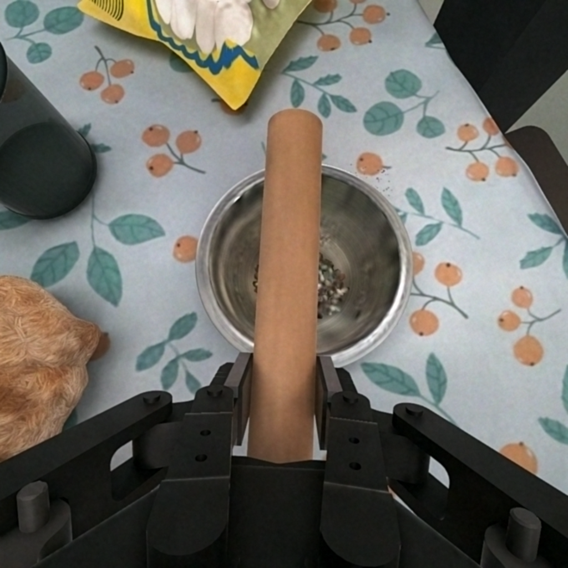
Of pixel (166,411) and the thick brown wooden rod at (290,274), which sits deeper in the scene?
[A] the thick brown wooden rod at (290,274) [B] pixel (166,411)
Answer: A
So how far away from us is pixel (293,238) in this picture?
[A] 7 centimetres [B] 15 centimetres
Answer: B
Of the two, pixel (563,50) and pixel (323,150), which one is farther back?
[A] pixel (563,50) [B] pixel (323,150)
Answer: A
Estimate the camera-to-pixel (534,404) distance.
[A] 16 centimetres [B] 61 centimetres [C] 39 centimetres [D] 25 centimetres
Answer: D
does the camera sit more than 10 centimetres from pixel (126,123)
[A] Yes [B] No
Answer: A
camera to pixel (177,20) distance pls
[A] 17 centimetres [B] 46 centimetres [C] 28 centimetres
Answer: C
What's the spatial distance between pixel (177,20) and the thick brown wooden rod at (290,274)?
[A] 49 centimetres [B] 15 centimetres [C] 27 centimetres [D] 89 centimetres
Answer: C
